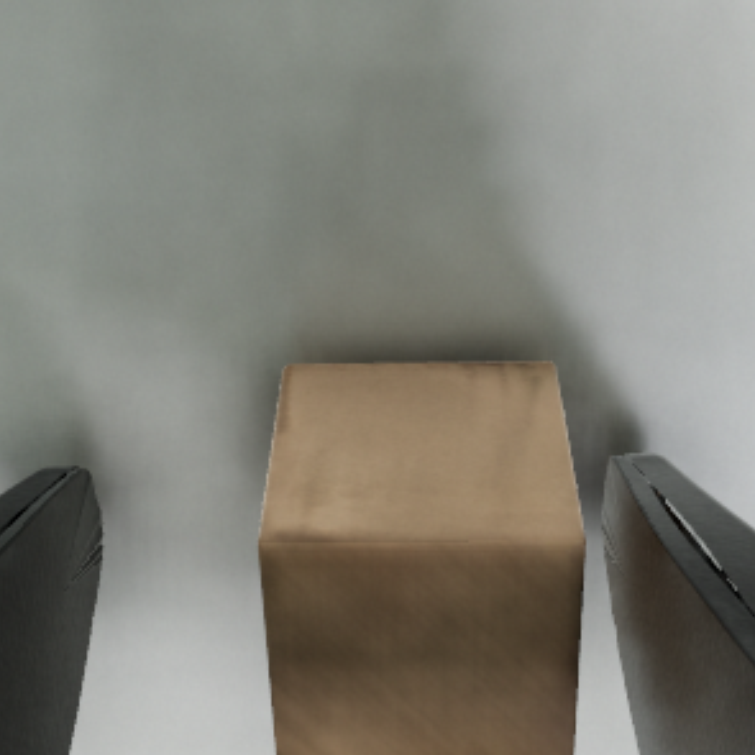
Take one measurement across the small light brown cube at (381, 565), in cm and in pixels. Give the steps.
Real size ≈ 2.9 cm
Edge pixels: (259, 565), (582, 565)
Size in pixels = 582 - 259 = 323 px
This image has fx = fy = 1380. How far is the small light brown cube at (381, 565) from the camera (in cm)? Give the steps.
Distance = focal length * real size / size in pixels = 1380 * 2.9 / 323 = 12.4 cm
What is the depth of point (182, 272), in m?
0.144
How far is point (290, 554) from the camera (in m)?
0.122
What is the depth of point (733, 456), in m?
0.152
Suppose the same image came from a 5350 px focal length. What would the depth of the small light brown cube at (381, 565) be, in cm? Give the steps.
Distance = focal length * real size / size in pixels = 5350 * 2.9 / 323 = 48.0 cm
